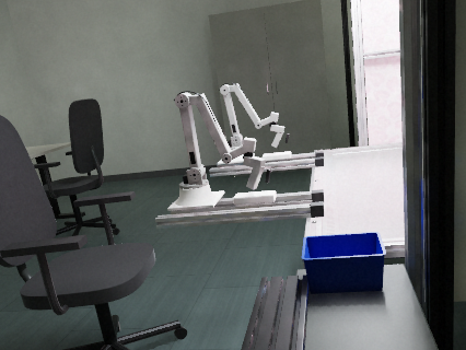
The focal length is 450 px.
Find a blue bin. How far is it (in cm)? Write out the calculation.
Location: (356, 270)
Endpoints: (305, 264), (383, 261)
Size in pixels = √((383 - 305)² + (264 - 261)²) = 78 px
Real size ≈ 13.5 cm
Depth = focal length × real size / size in pixels = 450 × 13.5 / 78 = 77.9 cm
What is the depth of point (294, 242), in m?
3.11
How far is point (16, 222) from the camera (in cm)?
171.3
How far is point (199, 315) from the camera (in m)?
2.30
